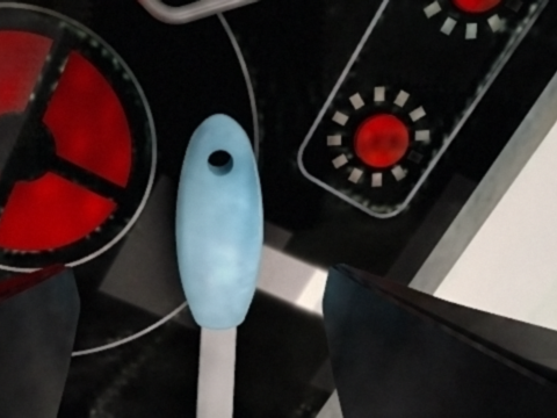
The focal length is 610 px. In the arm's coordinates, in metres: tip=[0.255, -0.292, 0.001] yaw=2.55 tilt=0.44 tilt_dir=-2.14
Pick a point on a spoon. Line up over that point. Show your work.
Spoon: pixel (217, 303)
Where the gripper would land: (202, 238)
Error right in the picture ~ 0.004 m
Error up in the picture ~ -0.017 m
Picture right, in the arm's axes = (cos(yaw), sin(yaw)) = (cos(2.55), sin(2.55)) = (-0.830, 0.558)
Picture up, in the arm's axes = (-sin(yaw), cos(yaw)) = (-0.558, -0.830)
Move = error right * picture right + error up * picture up = 0.004 * (-0.830, 0.558) + (-0.017) * (-0.558, -0.830) = (0.006, 0.016) m
Target = tip + move = (0.255, -0.292) + (0.006, 0.016) = (0.261, -0.276) m
Distance to move = sqrt(0.006**2 + 0.016**2) = 0.017 m
Lined up to begin with (within 0.02 m)? 0.017 < 0.02, so yes
